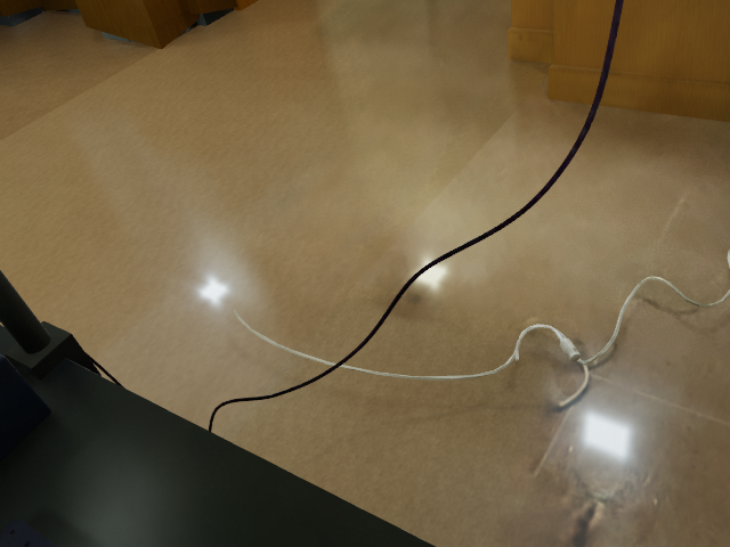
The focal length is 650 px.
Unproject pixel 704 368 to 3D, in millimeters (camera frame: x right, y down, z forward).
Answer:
(832, 233, 1585)

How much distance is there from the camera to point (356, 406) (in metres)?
1.699

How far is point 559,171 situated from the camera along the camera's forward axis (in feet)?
1.472

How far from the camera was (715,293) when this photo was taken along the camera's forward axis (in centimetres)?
175.5

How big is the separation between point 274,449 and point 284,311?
1.654ft

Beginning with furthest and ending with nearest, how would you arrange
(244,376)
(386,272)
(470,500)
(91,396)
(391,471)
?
(386,272) > (244,376) > (391,471) > (470,500) > (91,396)

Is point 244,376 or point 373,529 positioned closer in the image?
point 373,529

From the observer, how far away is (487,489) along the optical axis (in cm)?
145.6

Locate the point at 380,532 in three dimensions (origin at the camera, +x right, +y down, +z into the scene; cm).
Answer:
(1.3, 21.6, 53.9)

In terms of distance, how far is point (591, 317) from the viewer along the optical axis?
5.821ft

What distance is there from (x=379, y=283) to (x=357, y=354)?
0.298 m

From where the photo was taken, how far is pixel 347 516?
21.87 inches

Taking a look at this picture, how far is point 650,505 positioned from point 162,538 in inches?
44.69

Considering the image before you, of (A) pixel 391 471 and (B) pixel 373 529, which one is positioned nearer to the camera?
(B) pixel 373 529

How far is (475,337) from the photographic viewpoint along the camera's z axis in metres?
1.798

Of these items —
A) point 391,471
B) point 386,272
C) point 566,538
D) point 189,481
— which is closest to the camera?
point 189,481

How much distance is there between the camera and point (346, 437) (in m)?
1.633

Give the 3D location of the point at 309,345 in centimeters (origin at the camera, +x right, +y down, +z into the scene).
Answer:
(-16.2, 21.2, 189.5)

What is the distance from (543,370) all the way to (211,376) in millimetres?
931

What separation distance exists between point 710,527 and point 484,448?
48.3 centimetres

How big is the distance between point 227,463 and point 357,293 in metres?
1.414

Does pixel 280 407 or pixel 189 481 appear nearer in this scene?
pixel 189 481

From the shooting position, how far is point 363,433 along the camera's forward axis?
163.1 centimetres
